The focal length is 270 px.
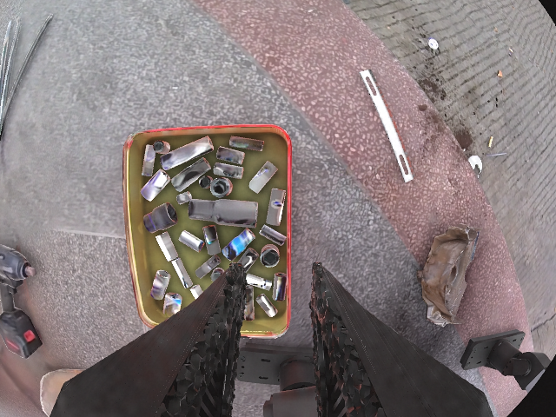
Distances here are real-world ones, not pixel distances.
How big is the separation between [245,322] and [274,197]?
19.3 centimetres

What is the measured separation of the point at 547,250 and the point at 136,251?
1238mm

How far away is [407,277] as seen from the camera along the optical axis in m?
0.39

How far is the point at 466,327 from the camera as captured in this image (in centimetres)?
40.4

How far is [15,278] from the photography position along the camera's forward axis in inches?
13.10

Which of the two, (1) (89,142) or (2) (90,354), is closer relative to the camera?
(1) (89,142)

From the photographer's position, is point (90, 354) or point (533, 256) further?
point (533, 256)

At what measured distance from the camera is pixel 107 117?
35.1cm

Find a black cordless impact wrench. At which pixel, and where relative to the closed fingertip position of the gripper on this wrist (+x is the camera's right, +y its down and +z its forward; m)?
(14, 262), offset (-0.520, 0.080, 0.229)

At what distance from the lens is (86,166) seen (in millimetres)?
360

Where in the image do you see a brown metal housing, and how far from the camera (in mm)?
(453,255), 325 mm

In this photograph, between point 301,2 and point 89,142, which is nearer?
point 301,2

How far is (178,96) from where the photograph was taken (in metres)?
0.35

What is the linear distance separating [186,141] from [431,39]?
0.62m

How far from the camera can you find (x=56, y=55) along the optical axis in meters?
0.33

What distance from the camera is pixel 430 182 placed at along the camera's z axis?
1.211 ft

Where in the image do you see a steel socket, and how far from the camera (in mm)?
(166, 241), 355 mm

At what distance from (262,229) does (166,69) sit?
0.29 m

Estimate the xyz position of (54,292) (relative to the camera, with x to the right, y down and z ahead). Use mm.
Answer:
(-457, 171, 387)

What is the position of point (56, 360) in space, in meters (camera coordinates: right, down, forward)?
(-0.542, 0.370, 0.409)
